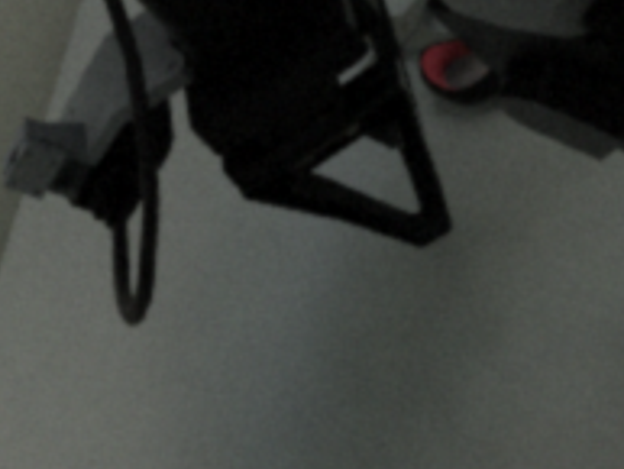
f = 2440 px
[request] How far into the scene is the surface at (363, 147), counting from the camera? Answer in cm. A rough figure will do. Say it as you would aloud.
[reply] One hundred one centimetres.
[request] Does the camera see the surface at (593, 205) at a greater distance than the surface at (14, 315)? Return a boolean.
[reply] False
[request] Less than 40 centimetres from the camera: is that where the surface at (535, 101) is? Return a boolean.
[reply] False
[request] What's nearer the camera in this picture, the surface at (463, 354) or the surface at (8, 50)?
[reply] The surface at (463, 354).
